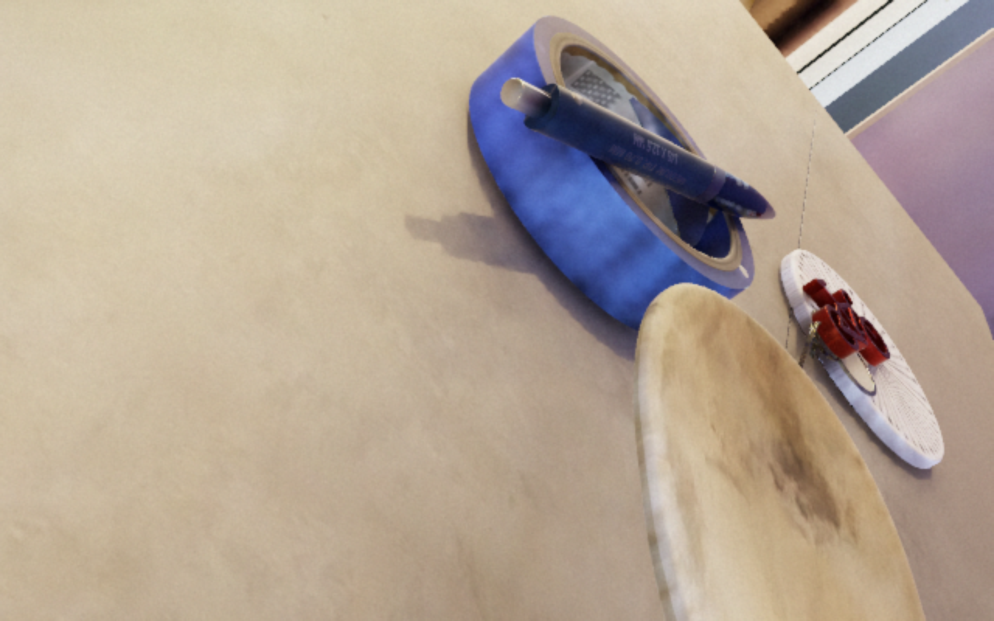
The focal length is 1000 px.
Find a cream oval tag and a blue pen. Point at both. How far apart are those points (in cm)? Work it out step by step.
Cream oval tag: pixel (859, 371), depth ≈ 37.9 cm
Blue pen: pixel (648, 157), depth ≈ 24.6 cm
Difference across the image ≈ 11.8 cm
Depth difference = 37.9 - 24.6 = 13.3 cm
Straight-line distance = √(difference across the image² + depth difference²) = √(11.8² + 13.3²) = 17.8 cm
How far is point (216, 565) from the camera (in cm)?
12.7
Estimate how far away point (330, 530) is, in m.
0.145
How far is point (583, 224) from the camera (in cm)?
24.6
